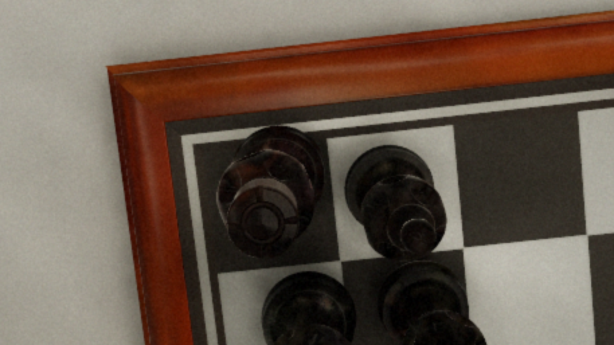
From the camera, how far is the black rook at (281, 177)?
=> 17.8 centimetres.
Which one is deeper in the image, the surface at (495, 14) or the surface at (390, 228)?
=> The surface at (495, 14).
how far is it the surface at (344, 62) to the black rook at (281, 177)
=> 6.0 centimetres.
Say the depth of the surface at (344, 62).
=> 22.2 centimetres.
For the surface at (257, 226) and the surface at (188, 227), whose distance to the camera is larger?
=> The surface at (188, 227).
